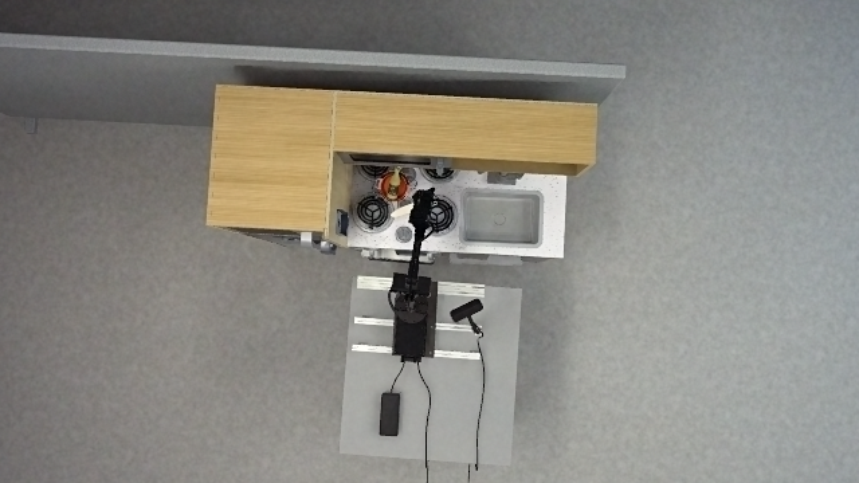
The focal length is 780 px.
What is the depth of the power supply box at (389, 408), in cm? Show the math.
Actual size ≈ 13.1 cm
Opposite edges: (389, 393), (389, 436)
Size in the image = 436 - 393 = 43 px
Distance = focal length × actual size / size in the image = 780 × 13.1 / 43 = 237.6 cm
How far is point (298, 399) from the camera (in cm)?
305.8
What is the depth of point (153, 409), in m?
3.06
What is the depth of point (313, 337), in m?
3.07
